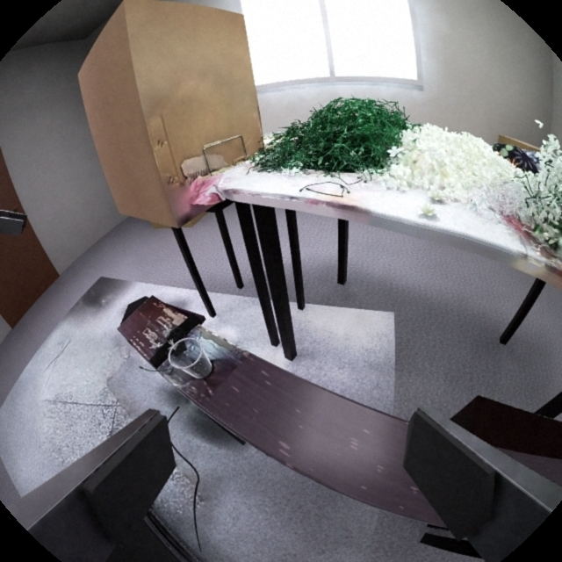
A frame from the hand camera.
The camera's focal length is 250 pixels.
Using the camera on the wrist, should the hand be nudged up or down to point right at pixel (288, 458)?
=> Down.
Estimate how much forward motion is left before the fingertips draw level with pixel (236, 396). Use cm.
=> 36.1 centimetres.
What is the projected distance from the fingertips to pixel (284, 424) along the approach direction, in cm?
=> 31.2 centimetres.
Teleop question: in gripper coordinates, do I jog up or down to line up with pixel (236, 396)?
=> Down.
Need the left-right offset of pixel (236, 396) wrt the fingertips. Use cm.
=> Left: 8.6 centimetres.
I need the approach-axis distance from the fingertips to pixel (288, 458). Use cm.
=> 26.6 centimetres.
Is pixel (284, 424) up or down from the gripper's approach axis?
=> Down.
